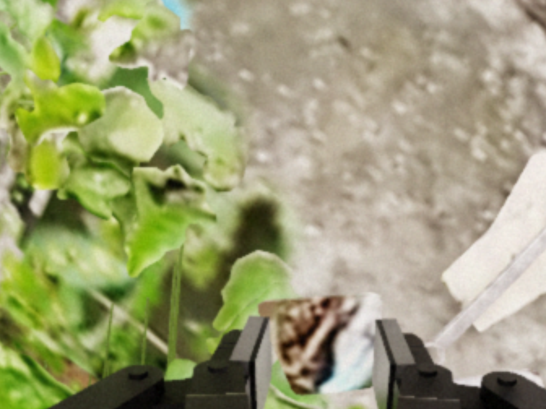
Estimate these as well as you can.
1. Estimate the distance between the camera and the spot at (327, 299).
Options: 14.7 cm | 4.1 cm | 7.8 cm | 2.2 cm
14.7 cm
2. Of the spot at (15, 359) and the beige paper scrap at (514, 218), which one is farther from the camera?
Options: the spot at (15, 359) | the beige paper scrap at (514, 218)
the beige paper scrap at (514, 218)
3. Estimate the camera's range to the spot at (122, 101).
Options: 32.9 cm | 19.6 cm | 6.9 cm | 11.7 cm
19.6 cm
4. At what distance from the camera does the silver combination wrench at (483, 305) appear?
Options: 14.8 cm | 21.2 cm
21.2 cm
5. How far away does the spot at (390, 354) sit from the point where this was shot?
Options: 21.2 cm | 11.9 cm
11.9 cm
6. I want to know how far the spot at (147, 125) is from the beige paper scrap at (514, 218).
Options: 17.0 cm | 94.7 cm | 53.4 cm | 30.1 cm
17.0 cm
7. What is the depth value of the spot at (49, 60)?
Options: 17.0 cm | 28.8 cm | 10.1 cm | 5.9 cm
17.0 cm
